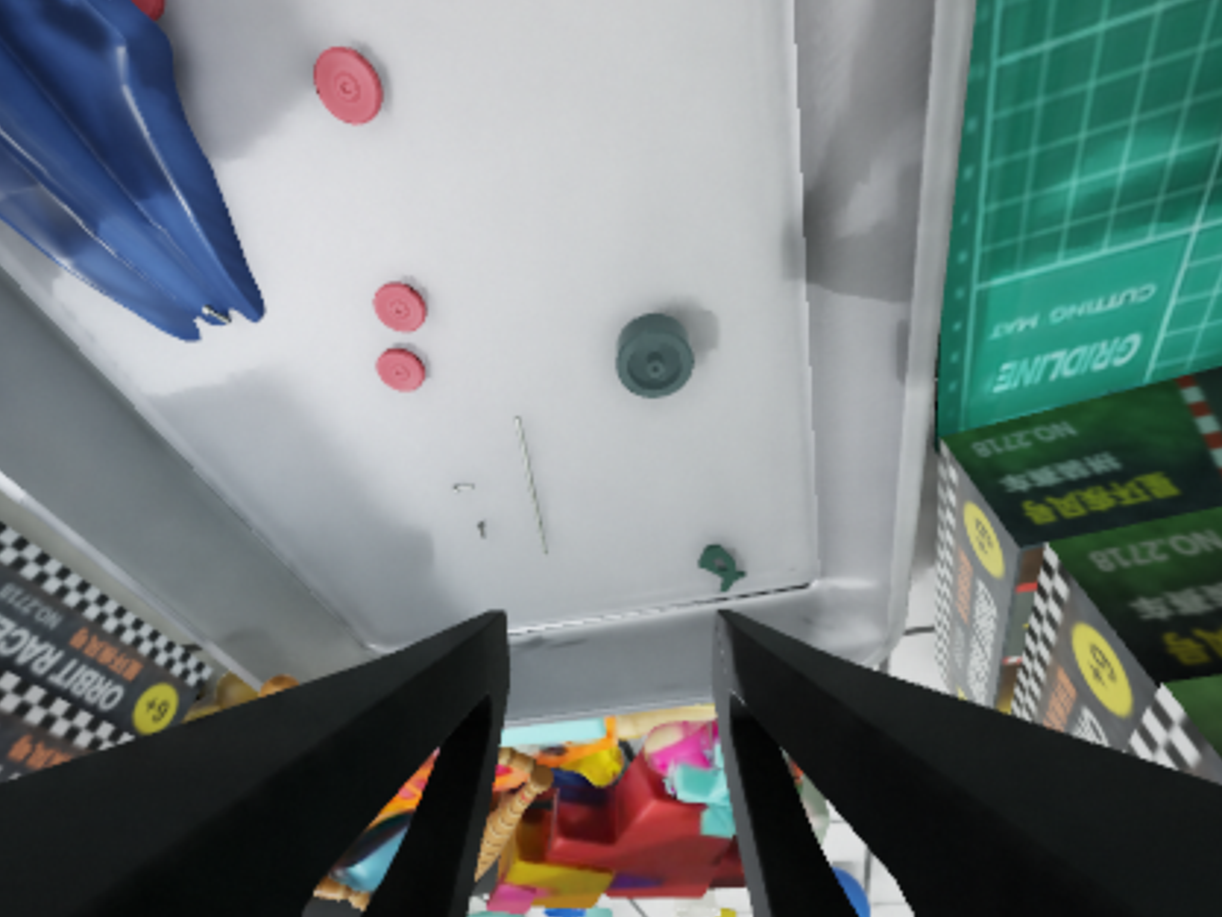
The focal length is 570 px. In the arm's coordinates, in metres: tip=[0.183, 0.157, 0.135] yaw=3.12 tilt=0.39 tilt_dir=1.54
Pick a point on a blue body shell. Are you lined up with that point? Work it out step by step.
Blue body shell: pixel (83, 159)
Going straight down, the gripper lands at: (613, 371)
Gap right in the picture ≈ -0.116 m
Gap up in the picture ≈ 0.058 m
Picture right, in the arm's axes = (cos(yaw), sin(yaw)) = (cos(3.12), sin(3.12)) = (-1.000, 0.022)
Picture up, in the arm's axes = (-sin(yaw), cos(yaw)) = (-0.022, -1.000)
Move = gap right × picture right + gap up × picture up = -0.116 × (-1.000, 0.022) + 0.058 × (-0.022, -1.000) = (0.115, -0.061) m
New position = tip + move = (0.183, 0.157) + (0.115, -0.061) = (0.298, 0.096) m
Length of the move = √(0.115² + (-0.061)²) = 0.130 m
Lined up (within 0.02 m)? 0.130 ≥ 0.02, so no
